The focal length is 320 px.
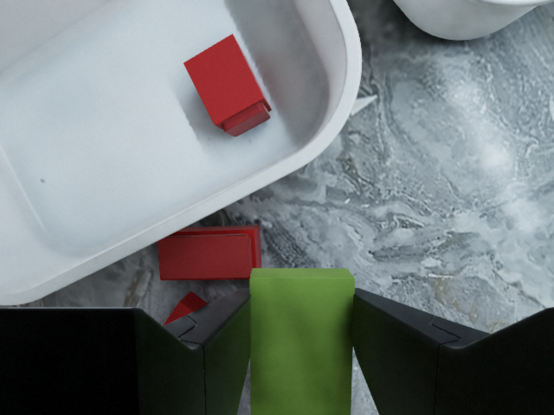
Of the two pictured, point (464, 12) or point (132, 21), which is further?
point (132, 21)

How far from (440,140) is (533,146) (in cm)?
5.4

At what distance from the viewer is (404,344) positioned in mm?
65

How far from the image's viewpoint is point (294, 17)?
0.632ft

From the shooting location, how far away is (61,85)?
8.57 inches

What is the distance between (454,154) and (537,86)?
0.195 feet

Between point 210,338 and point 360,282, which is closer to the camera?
point 210,338

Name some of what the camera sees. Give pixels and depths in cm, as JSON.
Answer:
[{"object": "red toy brick", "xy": [230, 112], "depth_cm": 17.4}]

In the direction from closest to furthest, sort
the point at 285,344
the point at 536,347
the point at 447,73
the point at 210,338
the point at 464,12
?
the point at 536,347 → the point at 210,338 → the point at 285,344 → the point at 464,12 → the point at 447,73

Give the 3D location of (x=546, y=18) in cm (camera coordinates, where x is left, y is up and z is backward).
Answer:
(-15.6, 10.9, -18.2)

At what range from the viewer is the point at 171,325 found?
0.065m

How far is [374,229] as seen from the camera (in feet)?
0.671

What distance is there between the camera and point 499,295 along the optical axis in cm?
19.9

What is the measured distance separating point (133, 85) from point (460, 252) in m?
0.239

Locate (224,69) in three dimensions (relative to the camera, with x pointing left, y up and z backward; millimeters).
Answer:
(29, 75, -173)

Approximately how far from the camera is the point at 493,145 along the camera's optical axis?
192 millimetres

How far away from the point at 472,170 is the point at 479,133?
0.89 inches

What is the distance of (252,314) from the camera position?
0.096 m
